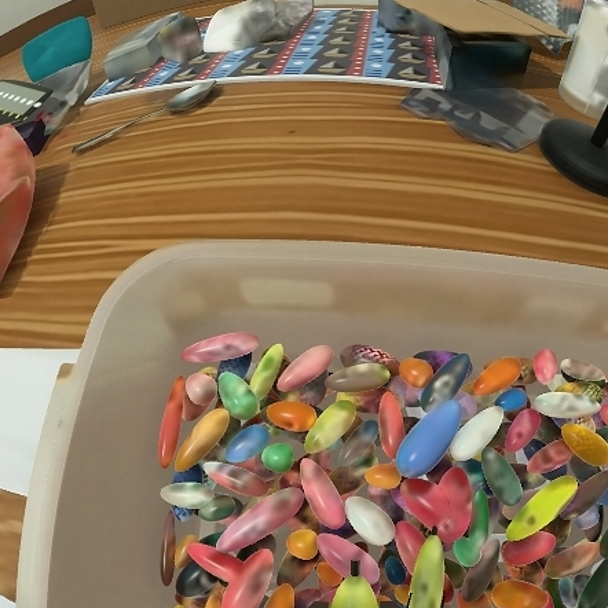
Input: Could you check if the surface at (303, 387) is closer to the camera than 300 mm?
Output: Yep.
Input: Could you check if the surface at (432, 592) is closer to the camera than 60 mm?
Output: Nope.
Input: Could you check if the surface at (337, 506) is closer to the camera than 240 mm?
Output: Yep.
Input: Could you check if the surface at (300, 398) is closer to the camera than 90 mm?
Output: Nope.
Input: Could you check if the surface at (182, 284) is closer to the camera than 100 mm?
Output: Nope.
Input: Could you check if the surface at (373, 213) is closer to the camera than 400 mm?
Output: Yep.
